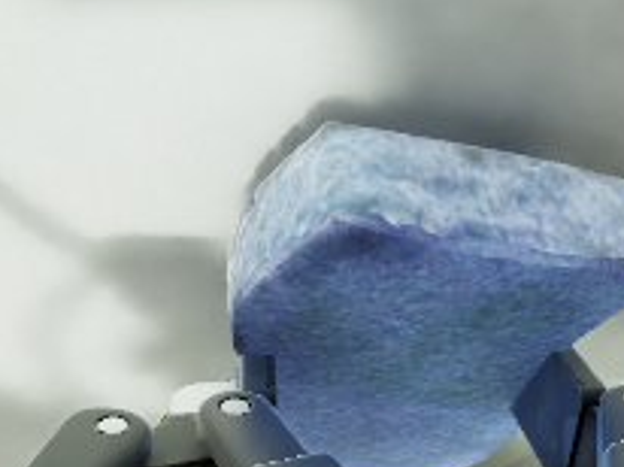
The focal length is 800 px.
the blue sponge at 495,268 range from camera (cm):
11.8
sensor-to-surface at 422,398 distance (cm):
15.7
the surface at 474,335 camera range (cm):
13.6
estimated 3D distance, the surface at 301,395 to the blue sponge at 495,268 (cm):
5.6
the surface at 619,238 distance to camera (cm):
12.7
3D distance between the surface at 365,186 and the surface at 422,398 (cm):
6.0
